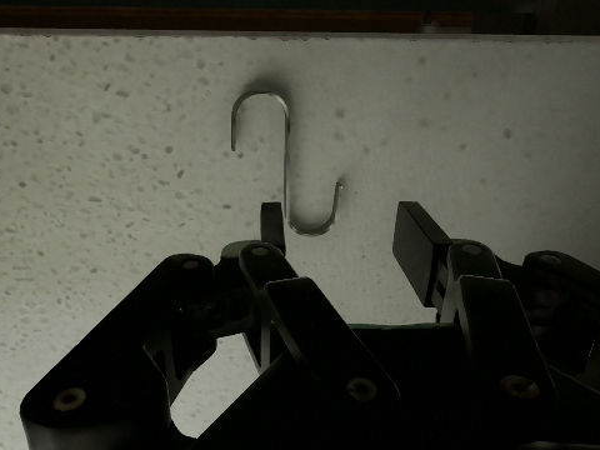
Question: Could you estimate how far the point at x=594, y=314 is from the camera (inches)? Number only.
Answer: 4.7

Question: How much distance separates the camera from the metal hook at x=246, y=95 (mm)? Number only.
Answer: 186

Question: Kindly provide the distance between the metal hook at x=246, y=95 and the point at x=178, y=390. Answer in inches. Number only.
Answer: 4.7

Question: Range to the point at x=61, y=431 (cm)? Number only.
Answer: 7.1

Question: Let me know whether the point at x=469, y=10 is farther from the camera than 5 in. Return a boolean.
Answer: True

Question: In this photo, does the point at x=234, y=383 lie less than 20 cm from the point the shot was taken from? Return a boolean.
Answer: False

